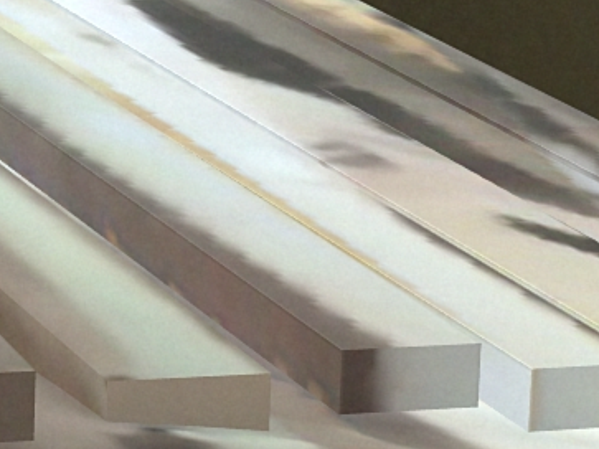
Q1. Checking: how far is the strip seen at (205, 250) from the spot at (385, 71)? Round it.
A1. About 8 inches apart.

Q2. Could you estimate how far the spot at (538, 195) is from the camera? Round it.
A2. It's roughly 28 inches from the lens.

Q3. depth of the spot at (246, 279)
Round it.
A3. Somewhere near 23 inches.

Q4. What's the range from the camera to the strip seen at (205, 250)? Round it.
A4. I'd say 24 inches.

Q5. Compute the depth of the spot at (514, 317) in camera coordinates. Round it.
A5. The depth is 23 inches.

Q6. I'd like to know which is nearer the camera: the spot at (157, 238) or the spot at (353, 89).
A6. The spot at (157, 238) is nearer the lens.

Q7. Find the depth of the spot at (385, 71). Round it.
A7. It's about 31 inches away.

Q8. Calculate the distance from the spot at (514, 317) to the spot at (157, 238). Round it.
A8. I'd say 2 inches.

